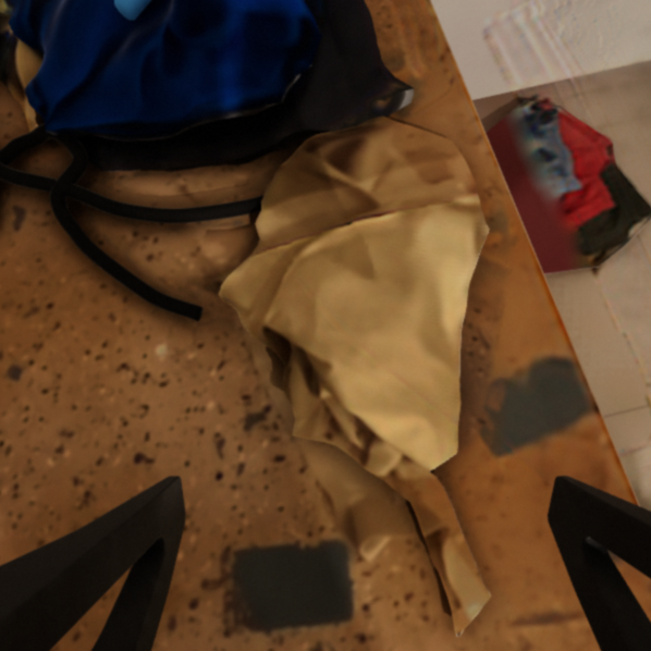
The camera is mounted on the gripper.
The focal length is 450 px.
Q1. Is the black cord at column 3, row 157 further back in the scene than the point at column 445, row 402?
A1. yes

Q2. How far off is the beige fabric scrap at column 353, row 344 from the point at column 89, row 50? Round it.
A2. ~18 centimeters

Q3. Q: distance between the dark cloth at column 345, row 93 and the point at column 557, row 451? Round it.
A3. ~19 centimeters

Q4. closer one? the beige fabric scrap at column 353, row 344 / the point at column 110, row 307
A4. the beige fabric scrap at column 353, row 344

